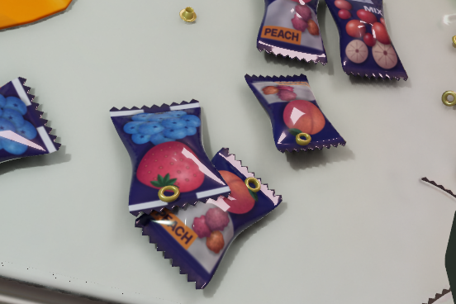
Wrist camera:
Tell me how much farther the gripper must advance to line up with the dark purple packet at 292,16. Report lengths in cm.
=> 21.5
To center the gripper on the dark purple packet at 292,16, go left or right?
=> right
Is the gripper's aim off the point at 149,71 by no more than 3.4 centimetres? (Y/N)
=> N
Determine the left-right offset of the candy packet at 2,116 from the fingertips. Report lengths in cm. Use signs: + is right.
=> -8.5
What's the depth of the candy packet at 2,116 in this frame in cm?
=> 25.0
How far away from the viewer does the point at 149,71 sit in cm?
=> 29.7
